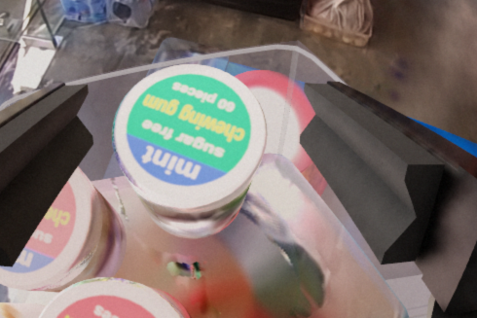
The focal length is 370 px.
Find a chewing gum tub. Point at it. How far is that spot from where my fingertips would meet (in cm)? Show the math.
Where the fingertips would meet: pixel (196, 105), depth ≈ 11.7 cm
Chewing gum tub: pixel (172, 158), depth ≈ 11.5 cm
Ahead = object depth − fingertip depth = 11.5 − 11.7 = -0.2 cm
Right of the fingertips ≈ -0.7 cm
Down from the fingertips ≈ 1.7 cm
Straight-line distance = √(ahead² + right² + down²) = √((-0.2)² + (-0.7)² + 1.7²) = 1.8 cm
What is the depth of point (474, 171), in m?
0.045
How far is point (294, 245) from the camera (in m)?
0.181
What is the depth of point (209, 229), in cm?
16.0
